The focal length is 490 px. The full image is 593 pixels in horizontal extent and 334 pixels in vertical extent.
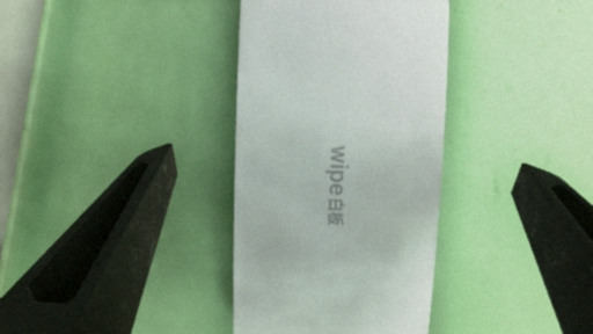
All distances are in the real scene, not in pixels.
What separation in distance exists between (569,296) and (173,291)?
128 mm

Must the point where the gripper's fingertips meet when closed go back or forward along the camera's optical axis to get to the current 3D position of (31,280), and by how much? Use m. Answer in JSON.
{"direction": "back", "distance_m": 0.046}

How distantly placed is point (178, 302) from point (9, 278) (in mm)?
57

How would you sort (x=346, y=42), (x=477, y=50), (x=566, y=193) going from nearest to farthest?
(x=566, y=193) → (x=346, y=42) → (x=477, y=50)

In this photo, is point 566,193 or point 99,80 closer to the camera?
point 566,193

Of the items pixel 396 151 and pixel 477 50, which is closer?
pixel 396 151

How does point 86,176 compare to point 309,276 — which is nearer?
point 309,276

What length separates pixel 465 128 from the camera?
0.550ft

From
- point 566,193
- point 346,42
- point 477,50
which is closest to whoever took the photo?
point 566,193

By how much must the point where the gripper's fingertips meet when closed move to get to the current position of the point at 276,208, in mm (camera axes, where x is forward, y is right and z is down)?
(16, -19, 11)

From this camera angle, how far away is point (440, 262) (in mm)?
173

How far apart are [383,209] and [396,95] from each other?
3.3cm

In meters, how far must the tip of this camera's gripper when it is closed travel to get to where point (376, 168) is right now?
0.017

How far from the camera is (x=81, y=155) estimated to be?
17.2 centimetres

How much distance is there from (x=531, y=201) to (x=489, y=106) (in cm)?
5.9

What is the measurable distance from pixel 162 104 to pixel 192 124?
0.040 ft

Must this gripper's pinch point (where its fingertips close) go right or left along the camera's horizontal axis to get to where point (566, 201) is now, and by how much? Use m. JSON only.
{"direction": "right", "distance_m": 0.049}

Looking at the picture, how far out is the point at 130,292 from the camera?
97 mm

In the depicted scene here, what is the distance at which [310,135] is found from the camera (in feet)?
0.460

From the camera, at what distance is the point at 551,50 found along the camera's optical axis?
0.538 ft

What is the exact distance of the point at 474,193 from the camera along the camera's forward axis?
17.0 cm

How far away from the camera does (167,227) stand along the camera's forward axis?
174mm

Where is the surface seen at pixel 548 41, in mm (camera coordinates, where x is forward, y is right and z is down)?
(164, 84, -42)

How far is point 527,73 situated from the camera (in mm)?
165

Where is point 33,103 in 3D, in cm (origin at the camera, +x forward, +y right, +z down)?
(15.8, -8.5, -2.0)

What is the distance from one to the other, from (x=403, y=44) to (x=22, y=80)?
0.133m

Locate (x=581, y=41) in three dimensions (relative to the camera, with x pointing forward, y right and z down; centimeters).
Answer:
(16.4, 9.5, -4.2)
